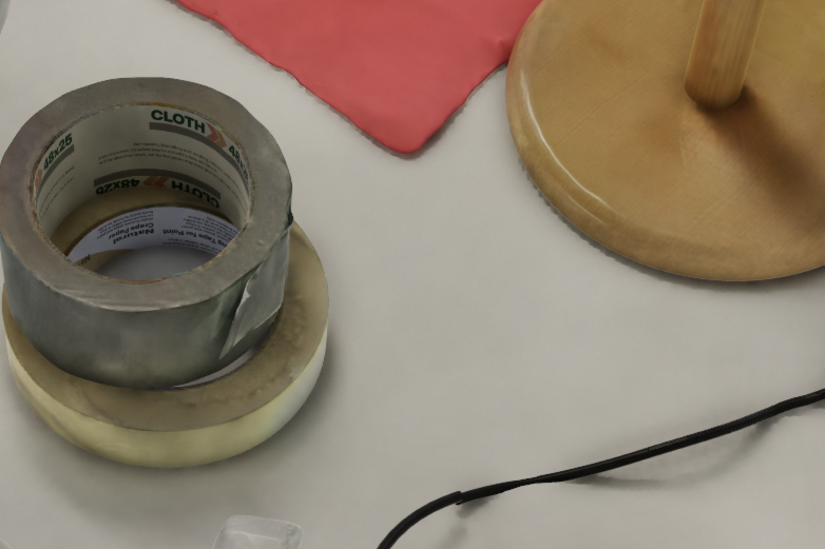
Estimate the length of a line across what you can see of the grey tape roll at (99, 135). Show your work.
Physical size ≈ 11.3 cm
Opposite edges: (144, 76), (144, 388)
Size in pixels = 388 - 76 = 312 px
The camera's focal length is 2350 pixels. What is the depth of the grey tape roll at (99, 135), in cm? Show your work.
Depth = focal length × physical size / size in pixels = 2350 × 11.3 / 312 = 85.1 cm
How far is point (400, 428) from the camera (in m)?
0.84
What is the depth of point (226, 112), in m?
0.83
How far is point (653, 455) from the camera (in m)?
0.83
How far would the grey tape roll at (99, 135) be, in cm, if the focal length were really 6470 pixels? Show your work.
Depth = focal length × physical size / size in pixels = 6470 × 11.3 / 312 = 234.3 cm
